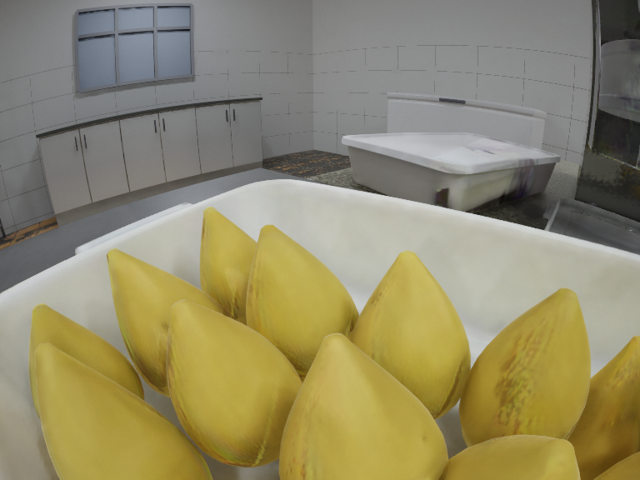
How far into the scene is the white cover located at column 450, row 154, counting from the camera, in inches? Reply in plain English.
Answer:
Looking through the camera, the white cover located at column 450, row 154 is about 17.6 inches away.
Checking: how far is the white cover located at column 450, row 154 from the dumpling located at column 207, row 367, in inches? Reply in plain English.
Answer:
Going straight from the white cover located at column 450, row 154 to the dumpling located at column 207, row 367 covers 17.9 inches.
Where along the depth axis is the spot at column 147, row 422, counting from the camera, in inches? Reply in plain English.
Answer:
The depth at the spot at column 147, row 422 is 3.3 inches.
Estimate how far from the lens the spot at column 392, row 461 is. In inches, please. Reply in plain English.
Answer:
The spot at column 392, row 461 is at a depth of 2.9 inches.
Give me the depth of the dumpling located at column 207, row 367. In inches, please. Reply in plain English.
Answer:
The camera's distance to the dumpling located at column 207, row 367 comes out to 3.9 inches.
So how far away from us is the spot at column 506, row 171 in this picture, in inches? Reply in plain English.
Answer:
Measured from the camera, the spot at column 506, row 171 is 17.1 inches away.
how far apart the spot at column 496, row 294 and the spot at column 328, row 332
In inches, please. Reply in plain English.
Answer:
The segment joining the spot at column 496, row 294 and the spot at column 328, row 332 has a length of 4.9 inches.
